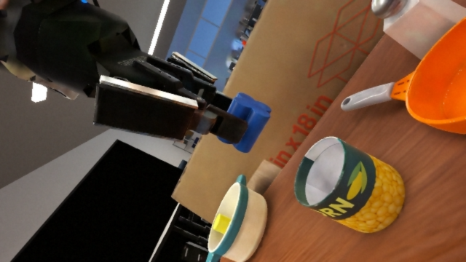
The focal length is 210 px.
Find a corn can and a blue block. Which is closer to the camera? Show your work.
Corn can: pixel (354, 192), depth ≈ 14.8 cm
Blue block: pixel (258, 110), depth ≈ 17.5 cm
Comparison: 14.8 < 17.5
Closer to the camera: corn can
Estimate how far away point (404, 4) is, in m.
0.17
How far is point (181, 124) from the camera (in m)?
0.14
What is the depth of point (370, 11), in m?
0.30
